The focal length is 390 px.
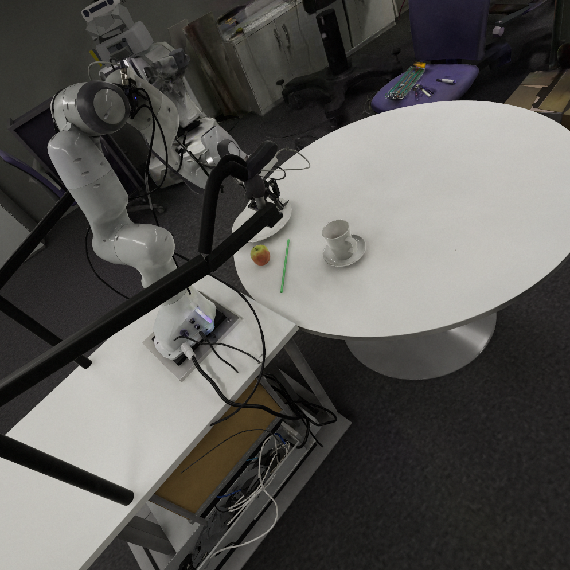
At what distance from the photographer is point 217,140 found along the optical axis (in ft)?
3.85

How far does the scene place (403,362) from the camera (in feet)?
5.74

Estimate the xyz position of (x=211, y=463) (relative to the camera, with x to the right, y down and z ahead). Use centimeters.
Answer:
(-21.6, 52.5, 115.6)

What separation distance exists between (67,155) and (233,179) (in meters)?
0.54

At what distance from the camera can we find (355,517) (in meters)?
1.44

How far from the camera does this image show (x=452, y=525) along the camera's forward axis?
52.07 inches

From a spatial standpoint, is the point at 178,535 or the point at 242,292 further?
the point at 242,292

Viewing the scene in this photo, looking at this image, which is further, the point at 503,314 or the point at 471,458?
the point at 503,314

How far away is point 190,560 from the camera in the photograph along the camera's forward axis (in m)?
1.20

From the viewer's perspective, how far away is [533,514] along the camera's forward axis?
1266 millimetres

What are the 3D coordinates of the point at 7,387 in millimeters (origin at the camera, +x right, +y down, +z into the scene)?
(-451, 167, 635)

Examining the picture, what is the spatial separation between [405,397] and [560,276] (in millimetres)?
884

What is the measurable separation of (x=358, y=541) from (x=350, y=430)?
39.5 centimetres

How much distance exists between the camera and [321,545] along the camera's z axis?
142.1cm

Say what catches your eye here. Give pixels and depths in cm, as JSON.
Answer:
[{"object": "white mug", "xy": [340, 245], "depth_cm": 120.1}]

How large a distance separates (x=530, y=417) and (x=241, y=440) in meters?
1.06

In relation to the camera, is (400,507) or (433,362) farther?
(433,362)

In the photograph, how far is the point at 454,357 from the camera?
1682 mm
